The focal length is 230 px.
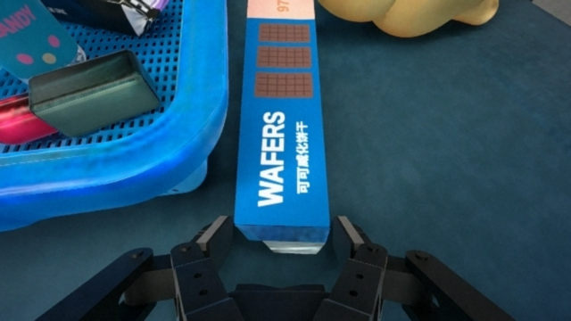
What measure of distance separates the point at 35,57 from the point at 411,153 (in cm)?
30.0

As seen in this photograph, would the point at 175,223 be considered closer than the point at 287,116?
No

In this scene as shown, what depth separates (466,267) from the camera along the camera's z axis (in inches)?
5.78

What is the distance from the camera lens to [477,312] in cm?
6.9

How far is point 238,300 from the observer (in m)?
0.074

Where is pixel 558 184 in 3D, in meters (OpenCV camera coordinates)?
(0.202, 0.018, 0.172)

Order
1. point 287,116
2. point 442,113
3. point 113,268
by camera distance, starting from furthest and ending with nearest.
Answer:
1. point 442,113
2. point 287,116
3. point 113,268

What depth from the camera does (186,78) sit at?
3.06 inches

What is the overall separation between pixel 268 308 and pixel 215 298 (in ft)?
0.053

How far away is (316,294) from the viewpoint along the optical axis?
7.7cm

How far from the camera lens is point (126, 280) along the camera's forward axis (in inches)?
3.27

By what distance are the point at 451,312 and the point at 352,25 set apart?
26.6 centimetres

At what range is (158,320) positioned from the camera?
0.133 metres

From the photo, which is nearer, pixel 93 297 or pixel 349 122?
pixel 93 297

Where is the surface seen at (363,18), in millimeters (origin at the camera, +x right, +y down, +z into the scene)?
(69, -127, 207)

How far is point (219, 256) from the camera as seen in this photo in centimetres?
12.5

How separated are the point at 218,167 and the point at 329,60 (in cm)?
15.0

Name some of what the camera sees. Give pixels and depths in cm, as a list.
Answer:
- blue wafer box [290,182]: 11.6 cm
- dark block [79,102]: 15.7 cm
- blue basket [198,98]: 7.4 cm
